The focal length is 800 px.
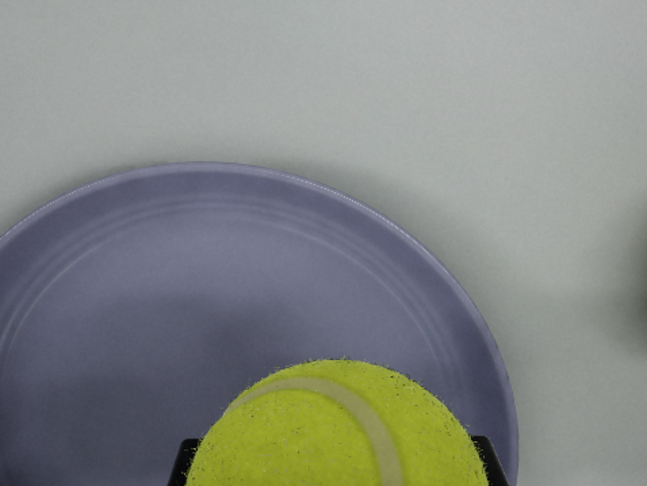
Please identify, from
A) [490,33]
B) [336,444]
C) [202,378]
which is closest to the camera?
[336,444]

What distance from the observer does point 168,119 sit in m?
0.267

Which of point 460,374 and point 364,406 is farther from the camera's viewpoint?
point 460,374

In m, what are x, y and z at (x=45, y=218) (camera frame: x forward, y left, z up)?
(0.246, 0.086, 0.007)

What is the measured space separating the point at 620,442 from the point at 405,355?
0.287ft

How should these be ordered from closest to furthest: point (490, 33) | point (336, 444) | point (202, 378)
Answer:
point (336, 444) → point (490, 33) → point (202, 378)

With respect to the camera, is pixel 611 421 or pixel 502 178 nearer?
pixel 502 178

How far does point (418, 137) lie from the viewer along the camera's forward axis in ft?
0.873

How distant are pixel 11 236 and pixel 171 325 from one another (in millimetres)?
62

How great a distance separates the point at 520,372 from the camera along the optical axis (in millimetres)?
287

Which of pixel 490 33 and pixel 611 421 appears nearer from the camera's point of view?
pixel 490 33

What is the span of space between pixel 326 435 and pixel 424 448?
0.019 metres

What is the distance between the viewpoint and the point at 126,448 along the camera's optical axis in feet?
0.953

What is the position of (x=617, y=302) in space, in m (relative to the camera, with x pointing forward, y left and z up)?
(0.279, -0.102, -0.021)

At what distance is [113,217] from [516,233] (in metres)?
0.135

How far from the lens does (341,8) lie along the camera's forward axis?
0.840ft

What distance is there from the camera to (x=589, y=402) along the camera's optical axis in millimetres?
289

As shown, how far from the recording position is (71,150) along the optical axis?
0.886 feet

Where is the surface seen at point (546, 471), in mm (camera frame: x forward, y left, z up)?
(296, -82, -84)

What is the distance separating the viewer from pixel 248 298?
0.275 metres

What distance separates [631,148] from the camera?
265 millimetres

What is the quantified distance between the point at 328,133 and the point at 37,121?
0.320 feet

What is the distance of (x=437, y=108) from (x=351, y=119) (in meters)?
0.029
